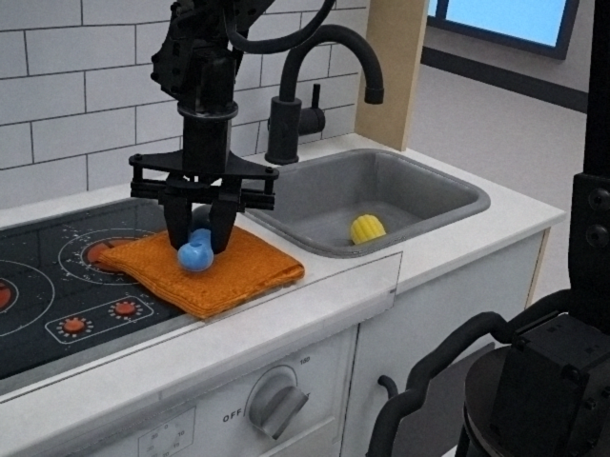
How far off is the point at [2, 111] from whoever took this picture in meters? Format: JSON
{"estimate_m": 0.597}
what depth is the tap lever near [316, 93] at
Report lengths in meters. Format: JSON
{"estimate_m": 0.791}
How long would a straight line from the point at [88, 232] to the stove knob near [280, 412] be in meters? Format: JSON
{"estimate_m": 0.212}
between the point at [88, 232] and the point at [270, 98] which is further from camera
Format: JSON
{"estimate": "point at [270, 98]"}
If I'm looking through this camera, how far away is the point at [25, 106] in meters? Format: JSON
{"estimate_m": 0.608}
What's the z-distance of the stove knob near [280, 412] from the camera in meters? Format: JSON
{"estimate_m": 0.520}
